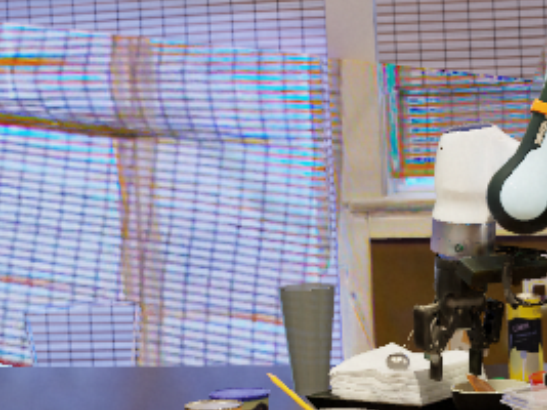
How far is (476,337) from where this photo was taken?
9.744 ft

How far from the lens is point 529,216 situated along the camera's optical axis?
9.155 feet

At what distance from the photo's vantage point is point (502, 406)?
304.1cm

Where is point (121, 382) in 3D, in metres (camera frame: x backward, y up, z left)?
(-3.692, -0.308, 0.263)

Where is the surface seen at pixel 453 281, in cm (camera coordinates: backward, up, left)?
(-291.5, -10.5, -24.5)

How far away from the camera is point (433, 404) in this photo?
3.105m

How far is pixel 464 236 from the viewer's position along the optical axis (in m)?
2.896

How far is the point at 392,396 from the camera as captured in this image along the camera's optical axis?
314.6cm

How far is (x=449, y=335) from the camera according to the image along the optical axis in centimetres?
293.2

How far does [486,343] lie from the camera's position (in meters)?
2.975
